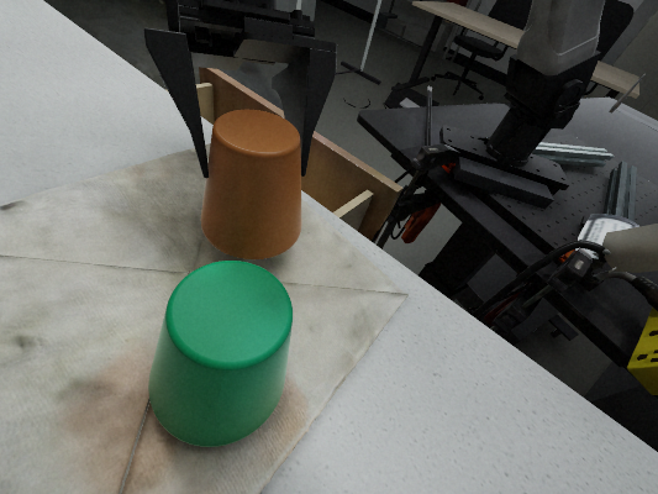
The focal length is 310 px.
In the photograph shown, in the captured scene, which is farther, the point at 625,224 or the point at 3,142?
the point at 625,224

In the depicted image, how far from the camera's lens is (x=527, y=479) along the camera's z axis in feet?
0.644

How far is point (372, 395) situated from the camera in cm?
20.8

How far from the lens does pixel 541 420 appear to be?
0.225 meters

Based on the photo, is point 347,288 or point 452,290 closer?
point 347,288

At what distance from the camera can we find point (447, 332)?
10.09 inches

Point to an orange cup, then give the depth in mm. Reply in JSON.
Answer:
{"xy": [238, 190], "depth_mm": 186}

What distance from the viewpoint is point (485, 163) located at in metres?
0.467

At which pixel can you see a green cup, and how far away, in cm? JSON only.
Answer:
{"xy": [224, 343], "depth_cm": 12.0}

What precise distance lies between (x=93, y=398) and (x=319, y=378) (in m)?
0.129

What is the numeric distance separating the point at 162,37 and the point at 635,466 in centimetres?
40.7

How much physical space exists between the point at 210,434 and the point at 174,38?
207 mm

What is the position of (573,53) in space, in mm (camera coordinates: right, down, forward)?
(265, -210, 339)

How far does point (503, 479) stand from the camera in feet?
0.633

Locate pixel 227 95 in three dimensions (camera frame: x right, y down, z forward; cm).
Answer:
(-18.8, -27.9, 56.7)

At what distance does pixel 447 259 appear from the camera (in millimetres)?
603

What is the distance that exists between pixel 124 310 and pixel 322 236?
0.544 feet

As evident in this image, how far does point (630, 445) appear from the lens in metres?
0.229

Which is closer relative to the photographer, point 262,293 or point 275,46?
point 262,293
